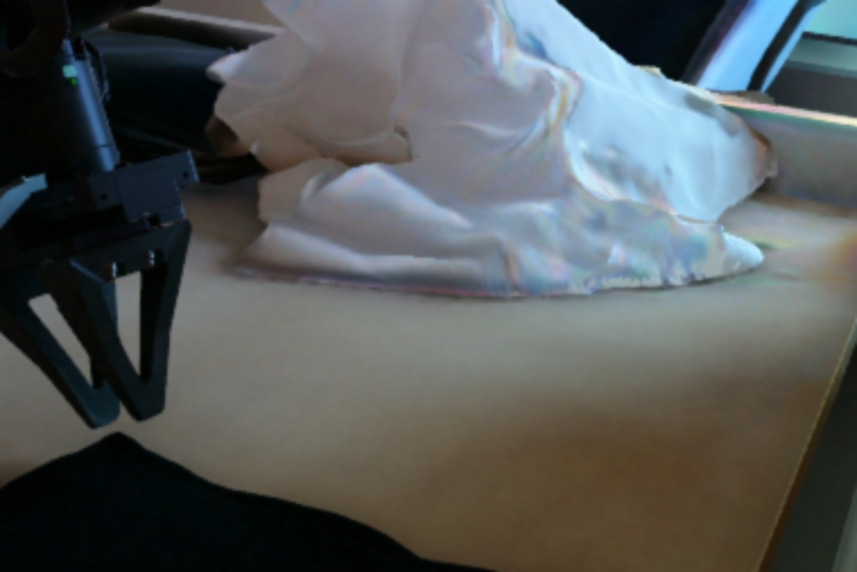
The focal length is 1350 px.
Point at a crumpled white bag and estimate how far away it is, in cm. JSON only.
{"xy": [435, 202], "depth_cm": 84.1}
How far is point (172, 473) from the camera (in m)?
0.560
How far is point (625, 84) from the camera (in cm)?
98.2
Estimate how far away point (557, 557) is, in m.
0.530
